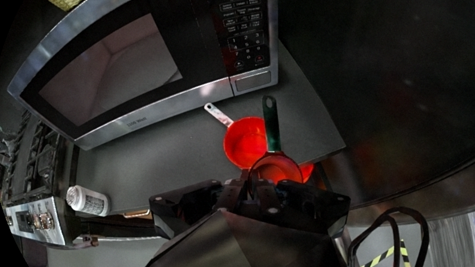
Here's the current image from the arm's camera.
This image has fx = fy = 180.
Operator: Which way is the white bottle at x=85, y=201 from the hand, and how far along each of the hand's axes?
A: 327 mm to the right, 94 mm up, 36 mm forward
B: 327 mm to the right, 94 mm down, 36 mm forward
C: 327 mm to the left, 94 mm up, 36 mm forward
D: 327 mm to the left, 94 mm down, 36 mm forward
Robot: D
